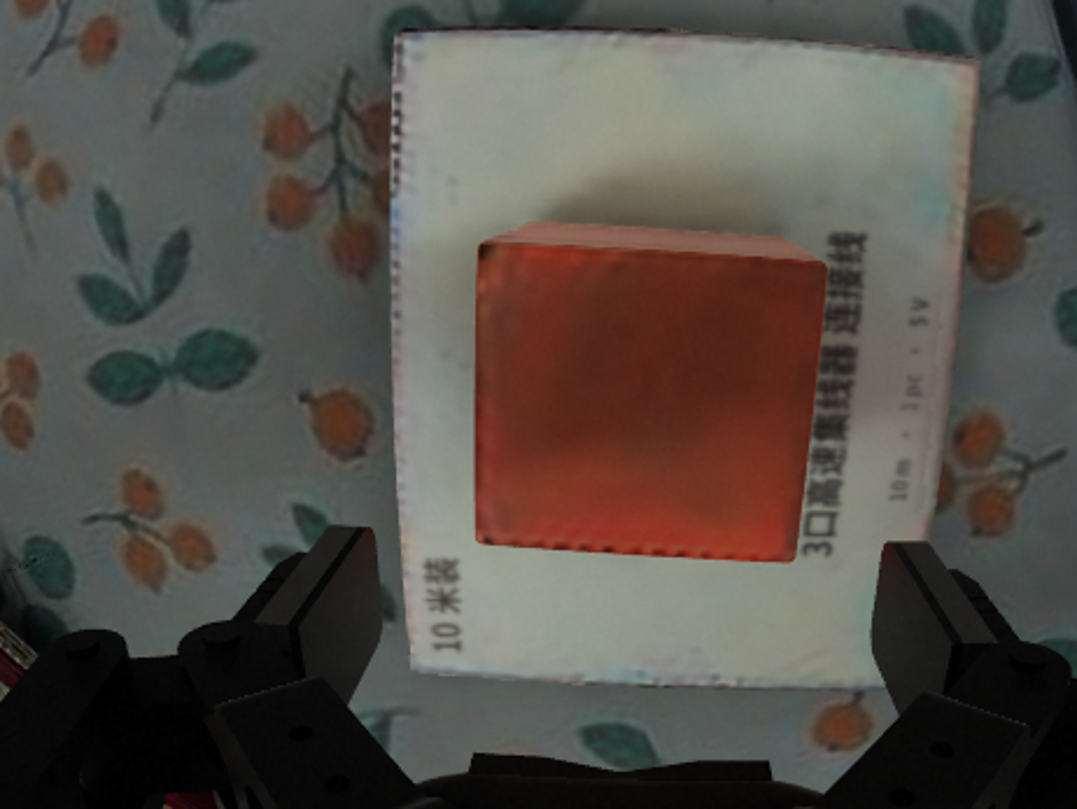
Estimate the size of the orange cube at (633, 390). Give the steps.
Actual size ≈ 7.2 cm
Edge pixels: (475, 380), (813, 402)
Size in the image = √((813 − 475)² + (402 − 380)²) = 339 px
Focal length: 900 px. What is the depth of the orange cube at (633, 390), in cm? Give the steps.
Distance = focal length × actual size ÷ size in the image = 900 × 7.2 ÷ 339 = 19.1 cm
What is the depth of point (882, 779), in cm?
7.5
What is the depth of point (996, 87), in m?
0.28
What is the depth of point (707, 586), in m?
0.28
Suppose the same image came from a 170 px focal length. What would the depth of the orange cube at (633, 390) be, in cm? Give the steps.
Distance = focal length × actual size ÷ size in the image = 170 × 7.2 ÷ 339 = 3.6 cm
